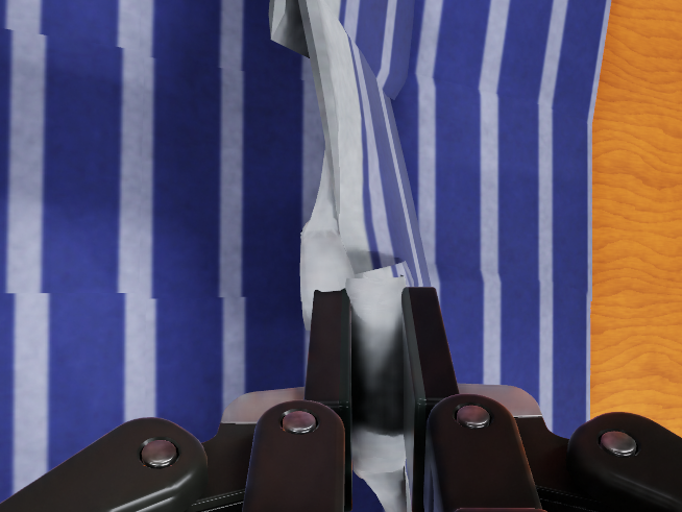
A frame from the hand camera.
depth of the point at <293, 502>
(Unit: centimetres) Looks like 9.3 cm.
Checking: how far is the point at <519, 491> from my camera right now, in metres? Approximately 0.094 m.
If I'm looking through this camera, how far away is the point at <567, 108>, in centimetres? I'd say 28.4 cm.
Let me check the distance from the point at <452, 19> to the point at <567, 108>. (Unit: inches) 2.3 in or so.
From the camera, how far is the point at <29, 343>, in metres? It's roughly 0.197 m from the lens.
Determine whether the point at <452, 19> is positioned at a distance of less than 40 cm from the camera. yes
